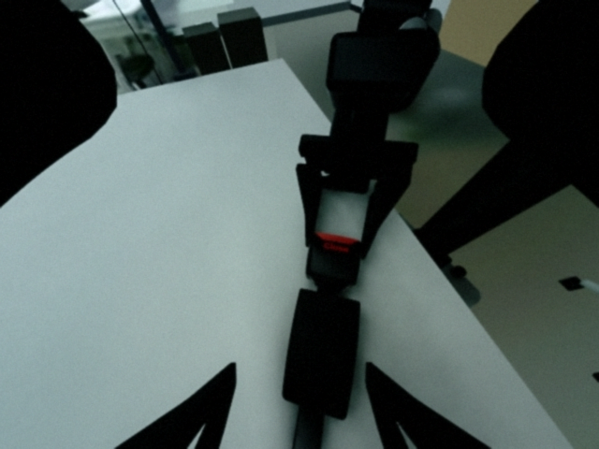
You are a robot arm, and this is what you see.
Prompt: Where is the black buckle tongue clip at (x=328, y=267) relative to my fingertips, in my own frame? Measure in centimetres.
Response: right by 2.4 centimeters; up by 4.4 centimeters; forward by 5.6 centimeters

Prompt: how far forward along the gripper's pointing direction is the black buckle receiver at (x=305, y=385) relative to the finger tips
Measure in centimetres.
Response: roughly 1.4 centimeters

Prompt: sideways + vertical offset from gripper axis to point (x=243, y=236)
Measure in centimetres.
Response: left by 6.8 centimeters; up by 6.4 centimeters

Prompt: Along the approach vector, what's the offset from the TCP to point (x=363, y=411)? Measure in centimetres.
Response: roughly 2.2 centimeters

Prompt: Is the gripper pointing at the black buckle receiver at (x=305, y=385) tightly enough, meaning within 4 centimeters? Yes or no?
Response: yes

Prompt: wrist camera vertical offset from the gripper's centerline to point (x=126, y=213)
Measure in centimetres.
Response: up by 9.0 centimeters

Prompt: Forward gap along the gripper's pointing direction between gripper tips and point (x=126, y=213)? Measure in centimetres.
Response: roughly 15.1 centimeters

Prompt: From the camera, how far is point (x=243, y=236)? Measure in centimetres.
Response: roughly 21.1 centimeters

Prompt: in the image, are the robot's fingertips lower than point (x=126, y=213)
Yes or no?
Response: yes

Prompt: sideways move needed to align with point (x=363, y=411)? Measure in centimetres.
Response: right by 4.6 centimeters

